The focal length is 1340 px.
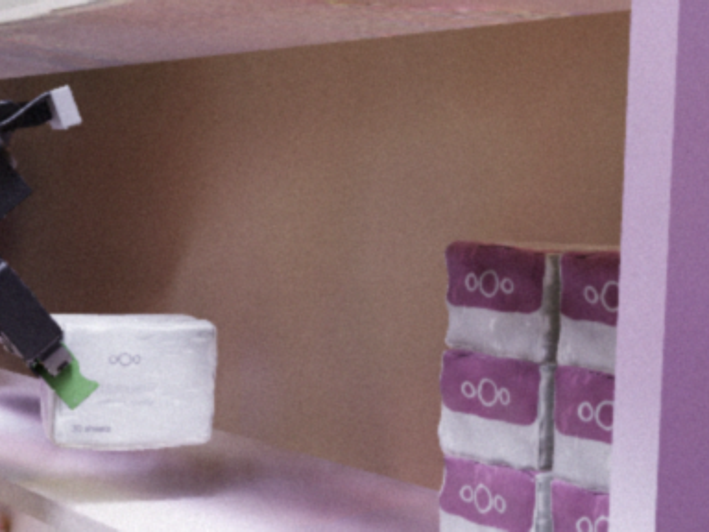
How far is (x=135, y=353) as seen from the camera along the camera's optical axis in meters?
0.813

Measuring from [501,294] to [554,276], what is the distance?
1.32 inches

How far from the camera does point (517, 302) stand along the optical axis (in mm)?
701

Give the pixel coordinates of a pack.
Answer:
(167, 375)

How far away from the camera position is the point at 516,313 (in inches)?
27.59

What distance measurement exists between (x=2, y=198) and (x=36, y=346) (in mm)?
92

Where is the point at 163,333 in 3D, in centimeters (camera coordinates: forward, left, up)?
(82.1, 11.8, -4.2)

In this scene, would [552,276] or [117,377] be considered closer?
[552,276]

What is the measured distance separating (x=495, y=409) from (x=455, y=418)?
0.102 feet

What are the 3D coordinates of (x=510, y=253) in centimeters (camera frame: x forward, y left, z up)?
(70.5, -8.2, 0.6)

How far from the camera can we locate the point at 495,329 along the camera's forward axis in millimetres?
713

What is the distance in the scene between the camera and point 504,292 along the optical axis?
0.708m

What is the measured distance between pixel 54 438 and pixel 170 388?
0.250 ft

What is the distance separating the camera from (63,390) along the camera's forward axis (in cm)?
79.7

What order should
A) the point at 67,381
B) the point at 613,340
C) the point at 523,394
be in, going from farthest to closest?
the point at 67,381 → the point at 523,394 → the point at 613,340

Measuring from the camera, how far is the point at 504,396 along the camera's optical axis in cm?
70.8

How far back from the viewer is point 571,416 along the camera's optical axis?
672 mm

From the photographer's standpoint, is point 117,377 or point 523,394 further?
point 117,377
